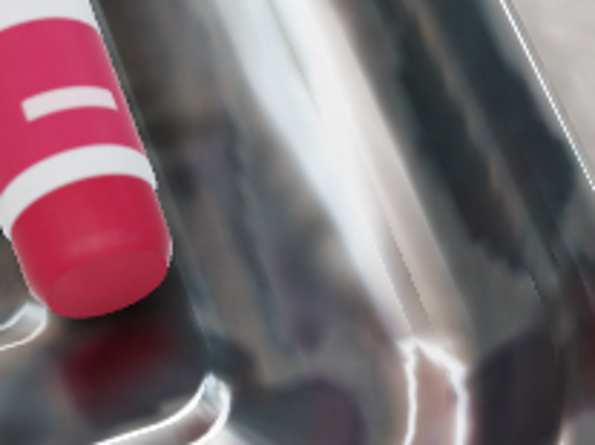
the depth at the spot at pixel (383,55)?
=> 0.221 metres
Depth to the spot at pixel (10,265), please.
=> 0.218 metres
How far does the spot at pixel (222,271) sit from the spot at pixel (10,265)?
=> 0.022 metres
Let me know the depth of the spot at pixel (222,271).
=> 0.219 metres
